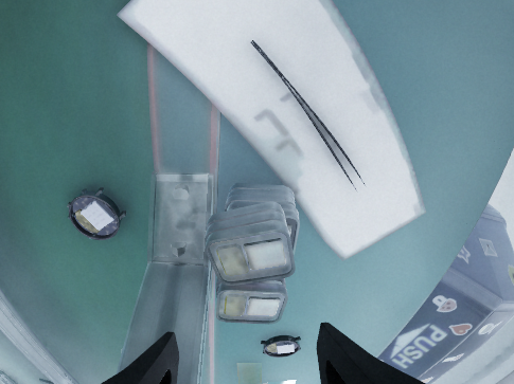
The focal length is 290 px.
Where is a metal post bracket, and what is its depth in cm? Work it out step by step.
Position in the image: (179, 229)
Edge pixels: (178, 266), (182, 172)
Size in the image = sqrt((182 - 178)^2 + (266 - 172)^2) = 94 px
Real size: about 6.1 cm
Depth = focal length * real size / size in the image = 290 * 6.1 / 94 = 18.8 cm
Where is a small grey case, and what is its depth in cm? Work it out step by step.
Position in the image: (267, 252)
Edge pixels: (210, 261), (292, 247)
Size in the image = sqrt((292 - 210)^2 + (261 - 247)^2) = 83 px
Real size: about 4.4 cm
Depth = focal length * real size / size in the image = 290 * 4.4 / 83 = 15.4 cm
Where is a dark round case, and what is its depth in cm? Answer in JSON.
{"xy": [98, 212], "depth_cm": 19.9}
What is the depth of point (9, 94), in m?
0.146
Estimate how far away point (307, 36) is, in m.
0.129
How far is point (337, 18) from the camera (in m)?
0.122
